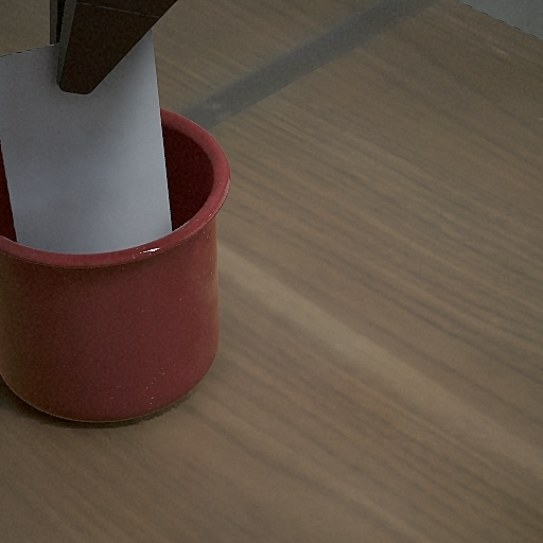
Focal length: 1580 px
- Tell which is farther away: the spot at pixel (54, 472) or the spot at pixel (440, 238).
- The spot at pixel (440, 238)
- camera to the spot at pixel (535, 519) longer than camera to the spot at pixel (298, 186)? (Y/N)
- N
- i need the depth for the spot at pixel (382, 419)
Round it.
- 55 centimeters
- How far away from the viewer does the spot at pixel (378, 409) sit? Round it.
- 55 centimeters
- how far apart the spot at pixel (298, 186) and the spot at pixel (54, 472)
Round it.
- 18 centimeters
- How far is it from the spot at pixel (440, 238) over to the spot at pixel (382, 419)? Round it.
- 11 centimeters
